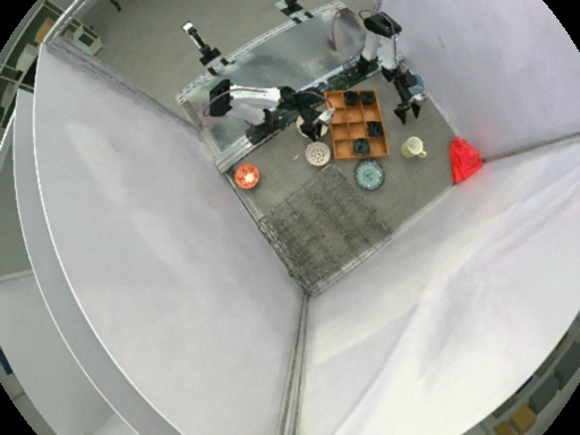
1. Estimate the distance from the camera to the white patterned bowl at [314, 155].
Around 1.048m
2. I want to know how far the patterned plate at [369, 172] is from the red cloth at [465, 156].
Around 0.556m
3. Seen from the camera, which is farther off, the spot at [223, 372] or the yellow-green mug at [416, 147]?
The yellow-green mug at [416, 147]
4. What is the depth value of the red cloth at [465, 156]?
Around 0.929m
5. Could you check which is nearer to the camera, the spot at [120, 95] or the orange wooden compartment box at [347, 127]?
The spot at [120, 95]
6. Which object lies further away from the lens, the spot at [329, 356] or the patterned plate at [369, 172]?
The patterned plate at [369, 172]
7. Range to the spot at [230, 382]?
Around 0.320m
